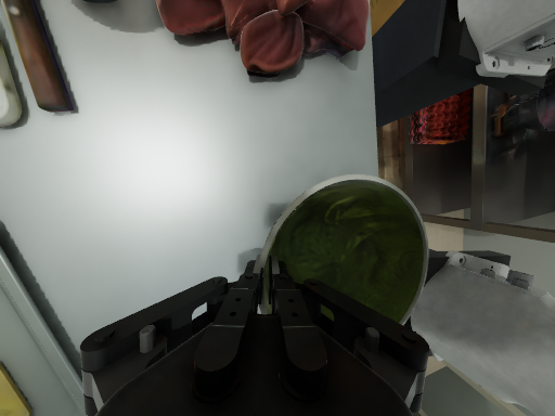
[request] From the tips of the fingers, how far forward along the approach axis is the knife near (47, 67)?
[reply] 2.7 cm.
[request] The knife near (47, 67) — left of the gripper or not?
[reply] Yes.
